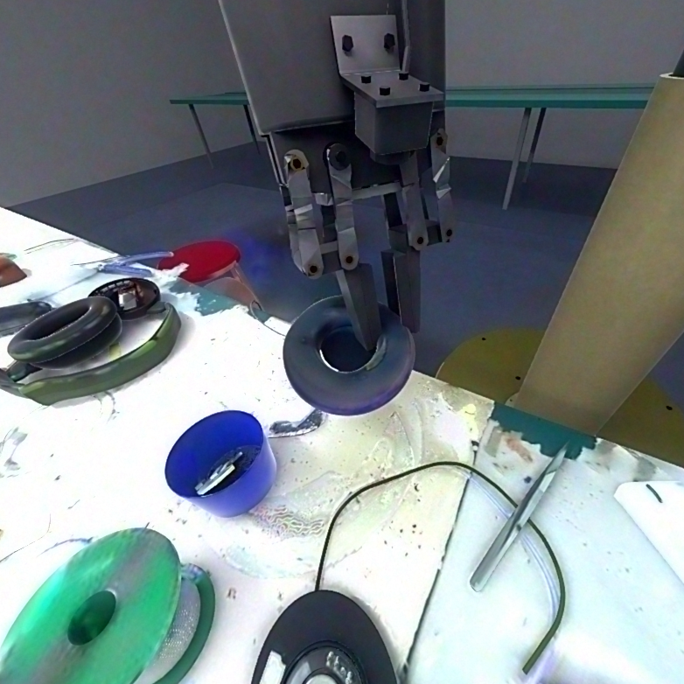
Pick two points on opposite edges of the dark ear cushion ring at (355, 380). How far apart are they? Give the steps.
Real size ≈ 8.2 cm
Edge pixels: (282, 345), (412, 368)
Size in pixels = √((412 - 282)² + (368 - 345)²) = 132 px
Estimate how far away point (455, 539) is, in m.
0.207
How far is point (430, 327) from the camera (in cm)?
149.4
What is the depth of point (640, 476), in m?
0.232
